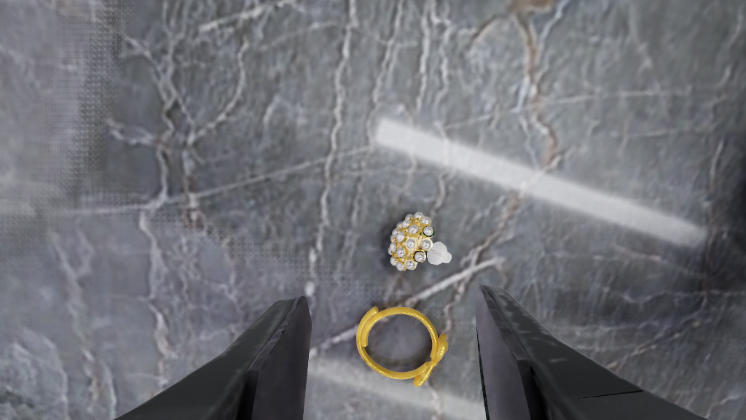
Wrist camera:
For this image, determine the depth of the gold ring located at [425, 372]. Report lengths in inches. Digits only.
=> 7.2
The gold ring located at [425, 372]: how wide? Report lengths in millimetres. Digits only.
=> 23
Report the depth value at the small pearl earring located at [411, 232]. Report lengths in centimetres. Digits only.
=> 16.5
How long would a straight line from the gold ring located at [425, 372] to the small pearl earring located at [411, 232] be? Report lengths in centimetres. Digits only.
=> 4.2
